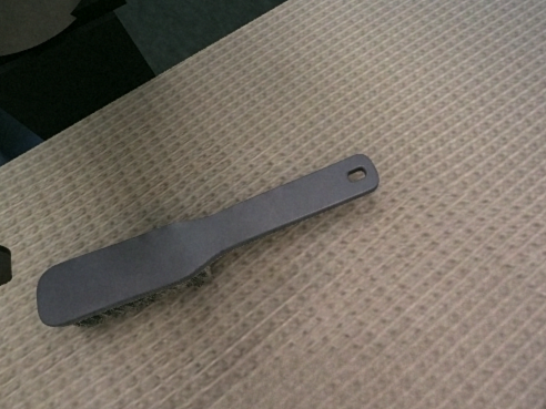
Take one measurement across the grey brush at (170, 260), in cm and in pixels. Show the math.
True size: about 20.5 cm
Endpoints: (37, 309), (378, 185)
Apparent size = sqrt((378 - 37)^2 + (309 - 185)^2) = 363 px
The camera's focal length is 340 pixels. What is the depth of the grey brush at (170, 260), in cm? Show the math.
Depth = focal length * true size / apparent size = 340 * 20.5 / 363 = 19.2 cm
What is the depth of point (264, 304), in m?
0.216
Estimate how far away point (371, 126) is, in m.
0.258
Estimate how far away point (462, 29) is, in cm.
28.7
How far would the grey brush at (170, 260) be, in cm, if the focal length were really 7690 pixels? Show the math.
Depth = focal length * true size / apparent size = 7690 * 20.5 / 363 = 434.3 cm
